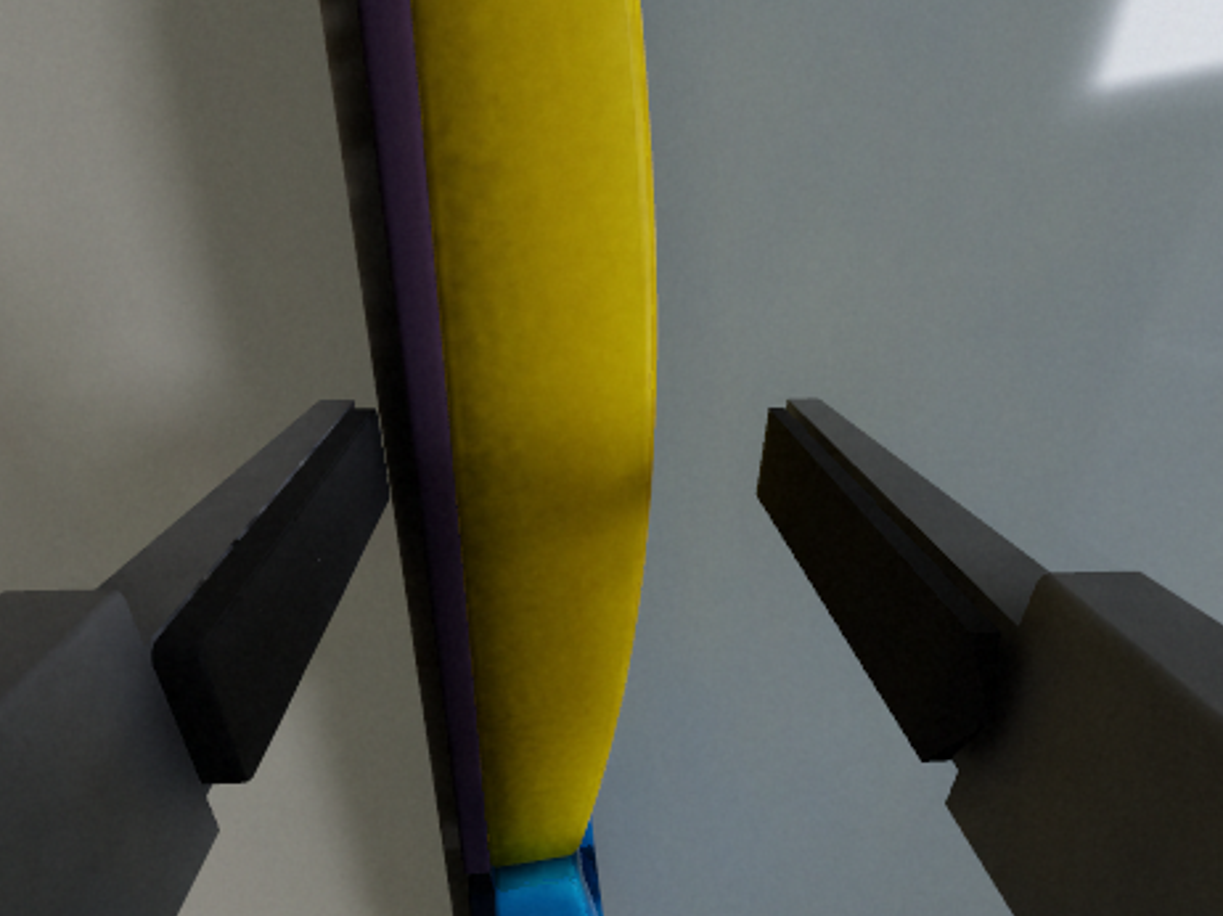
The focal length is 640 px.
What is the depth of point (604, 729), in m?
0.101
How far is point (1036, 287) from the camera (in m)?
0.133
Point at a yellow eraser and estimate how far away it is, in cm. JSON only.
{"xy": [514, 104], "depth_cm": 6.1}
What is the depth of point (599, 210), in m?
0.066
